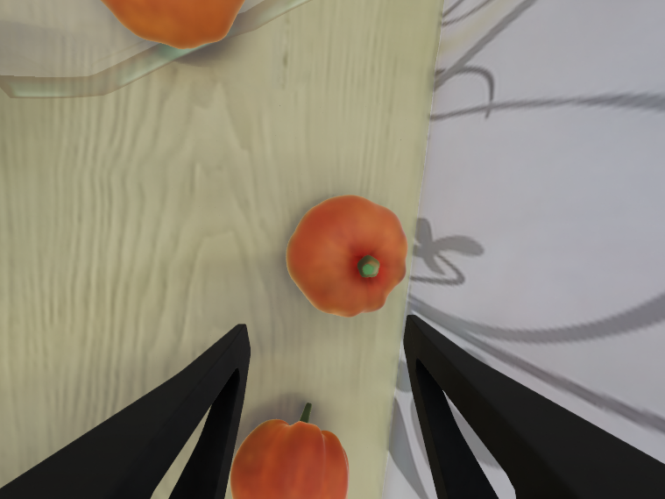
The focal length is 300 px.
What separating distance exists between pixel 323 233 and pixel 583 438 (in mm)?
144

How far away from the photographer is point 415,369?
97mm

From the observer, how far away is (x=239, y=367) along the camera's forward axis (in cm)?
9.9

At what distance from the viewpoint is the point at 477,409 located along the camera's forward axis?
61 millimetres

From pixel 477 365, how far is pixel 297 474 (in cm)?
16.5

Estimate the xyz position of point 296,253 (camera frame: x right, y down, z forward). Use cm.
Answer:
(-2.2, 0.3, 18.6)

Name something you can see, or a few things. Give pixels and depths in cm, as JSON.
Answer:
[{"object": "orange pumpkin", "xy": [342, 270], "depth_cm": 17.9}]

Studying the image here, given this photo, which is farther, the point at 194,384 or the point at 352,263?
the point at 352,263

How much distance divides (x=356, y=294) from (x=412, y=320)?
86mm

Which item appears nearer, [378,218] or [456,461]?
[456,461]

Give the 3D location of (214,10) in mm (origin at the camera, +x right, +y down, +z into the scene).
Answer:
(-56, -113, 144)

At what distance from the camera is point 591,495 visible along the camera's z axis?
3.8 centimetres

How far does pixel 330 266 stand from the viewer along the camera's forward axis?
17.6 centimetres

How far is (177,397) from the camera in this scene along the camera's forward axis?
64 millimetres

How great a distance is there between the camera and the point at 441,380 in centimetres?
7.8

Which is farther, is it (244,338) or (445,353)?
(244,338)

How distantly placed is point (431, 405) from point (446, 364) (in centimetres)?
2.4

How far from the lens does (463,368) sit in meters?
0.069
